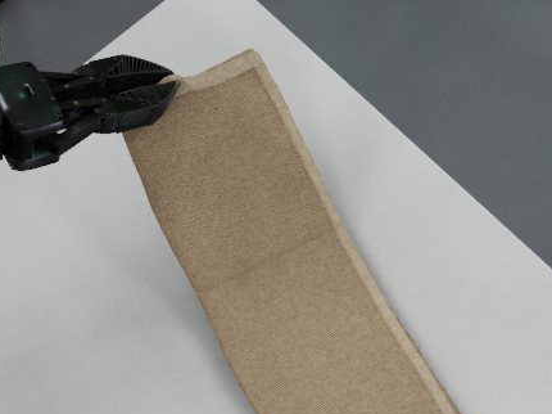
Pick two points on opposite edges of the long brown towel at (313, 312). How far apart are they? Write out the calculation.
True size ≈ 16.2 cm
Endpoints: (227, 362), (373, 278)
Size in pixels = √((373 − 227)² + (362 − 278)²) = 168 px
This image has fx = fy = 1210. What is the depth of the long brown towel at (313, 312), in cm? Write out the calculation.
Distance = focal length × true size ÷ size in pixels = 1210 × 16.2 ÷ 168 = 116.7 cm
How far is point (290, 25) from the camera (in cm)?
233.1
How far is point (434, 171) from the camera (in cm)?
122.1
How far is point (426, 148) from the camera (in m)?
2.155
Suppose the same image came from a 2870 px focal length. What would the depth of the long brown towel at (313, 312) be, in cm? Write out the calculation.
Distance = focal length × true size ÷ size in pixels = 2870 × 16.2 ÷ 168 = 276.8 cm
